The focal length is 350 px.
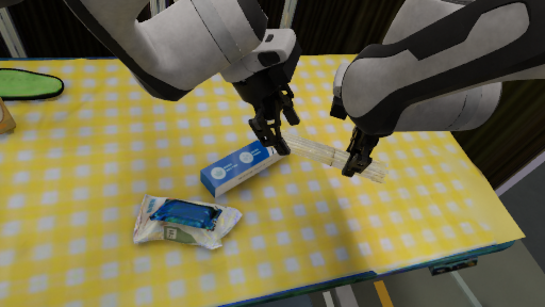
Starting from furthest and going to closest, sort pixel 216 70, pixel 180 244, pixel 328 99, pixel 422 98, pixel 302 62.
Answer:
pixel 302 62
pixel 328 99
pixel 180 244
pixel 216 70
pixel 422 98

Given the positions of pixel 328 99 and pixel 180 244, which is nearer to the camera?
pixel 180 244

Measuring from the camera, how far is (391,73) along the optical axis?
336 millimetres

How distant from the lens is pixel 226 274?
0.63m

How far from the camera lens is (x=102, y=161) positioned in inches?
28.60

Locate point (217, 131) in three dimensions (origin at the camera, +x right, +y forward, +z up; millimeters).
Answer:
(-131, 834, 52)

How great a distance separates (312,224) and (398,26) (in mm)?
426

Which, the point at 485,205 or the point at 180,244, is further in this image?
the point at 485,205

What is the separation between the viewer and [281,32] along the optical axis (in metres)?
0.53

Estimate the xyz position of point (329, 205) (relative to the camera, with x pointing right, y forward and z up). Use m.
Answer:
(0.124, 0.761, -0.113)

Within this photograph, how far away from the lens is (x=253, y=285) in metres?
0.62

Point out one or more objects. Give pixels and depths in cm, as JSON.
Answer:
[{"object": "blue small packet", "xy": [202, 213], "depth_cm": 63.0}]

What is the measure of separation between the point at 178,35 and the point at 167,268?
410mm

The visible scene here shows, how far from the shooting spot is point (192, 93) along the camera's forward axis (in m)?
0.90

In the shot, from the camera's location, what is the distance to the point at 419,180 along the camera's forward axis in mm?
854

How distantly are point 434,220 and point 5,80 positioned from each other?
1024 millimetres

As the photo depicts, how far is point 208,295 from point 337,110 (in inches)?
15.02

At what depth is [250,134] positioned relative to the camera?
84.7cm
